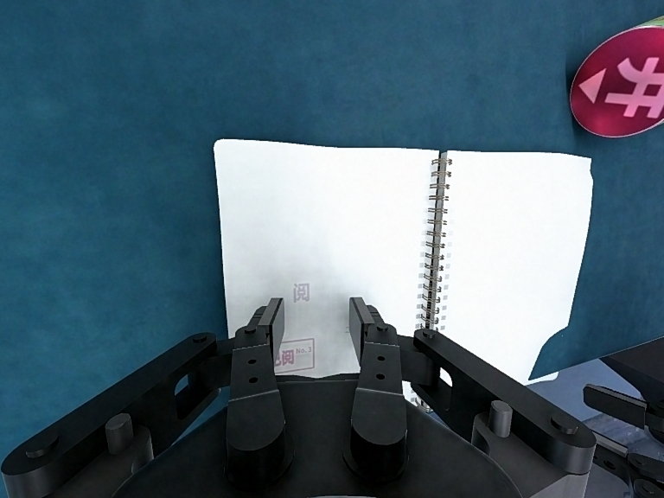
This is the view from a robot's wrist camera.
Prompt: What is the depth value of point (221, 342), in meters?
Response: 0.111 meters

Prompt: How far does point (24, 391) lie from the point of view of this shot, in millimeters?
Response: 165 millimeters

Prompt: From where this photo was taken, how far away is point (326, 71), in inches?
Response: 6.6 inches

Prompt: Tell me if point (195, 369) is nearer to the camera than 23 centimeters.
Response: Yes

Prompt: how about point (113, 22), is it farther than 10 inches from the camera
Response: No

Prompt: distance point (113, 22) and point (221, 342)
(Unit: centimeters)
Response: 17.9 centimeters

